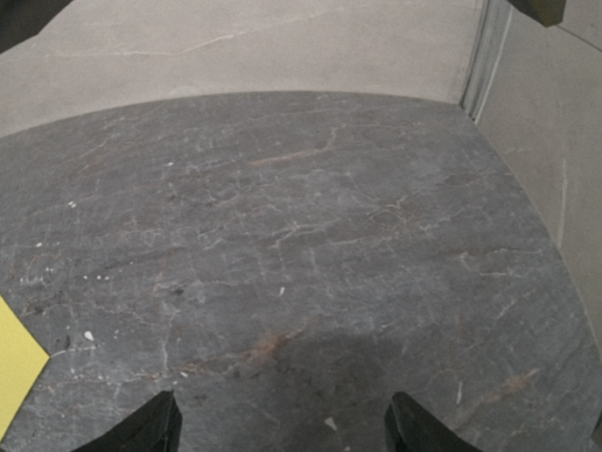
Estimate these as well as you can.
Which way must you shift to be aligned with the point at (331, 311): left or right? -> right
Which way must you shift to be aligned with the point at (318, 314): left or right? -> right
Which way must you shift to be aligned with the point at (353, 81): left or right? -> right
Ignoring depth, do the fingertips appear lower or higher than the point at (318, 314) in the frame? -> lower
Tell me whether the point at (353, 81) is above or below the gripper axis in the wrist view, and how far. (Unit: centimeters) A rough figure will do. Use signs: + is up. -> +16
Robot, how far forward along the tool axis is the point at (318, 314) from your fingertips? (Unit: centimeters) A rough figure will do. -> 9
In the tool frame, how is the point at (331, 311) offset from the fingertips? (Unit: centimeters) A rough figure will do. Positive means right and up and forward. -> [+3, -2, +9]
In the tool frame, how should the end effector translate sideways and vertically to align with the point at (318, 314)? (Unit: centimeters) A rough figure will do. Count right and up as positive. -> [+2, -2]
